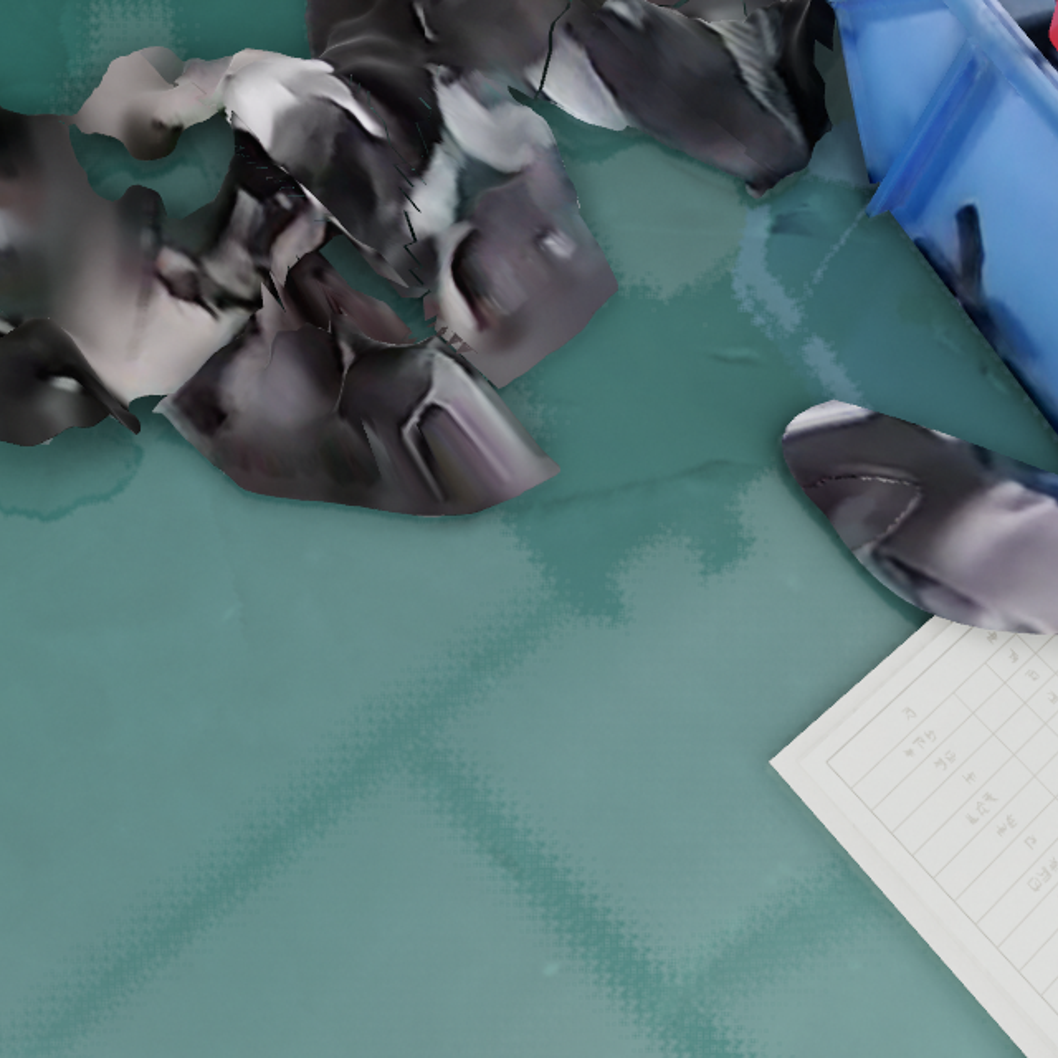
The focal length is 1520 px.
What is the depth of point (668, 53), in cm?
42.6
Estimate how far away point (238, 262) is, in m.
0.39
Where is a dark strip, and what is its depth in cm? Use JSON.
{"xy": [938, 546], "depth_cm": 37.3}
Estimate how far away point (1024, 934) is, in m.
0.34
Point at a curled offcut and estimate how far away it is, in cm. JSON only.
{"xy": [308, 152], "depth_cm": 38.2}
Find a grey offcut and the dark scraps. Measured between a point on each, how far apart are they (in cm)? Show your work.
Grey offcut: at (490, 290), depth ~ 39.2 cm
Dark scraps: at (283, 428), depth ~ 36.6 cm
Difference in the image plane ~ 6.3 cm
Depth difference = 39.2 - 36.6 = 2.6 cm
Total distance = sqrt(difference in the image plane**2 + depth difference**2) = sqrt(6.3**2 + 2.6**2) = 6.8 cm
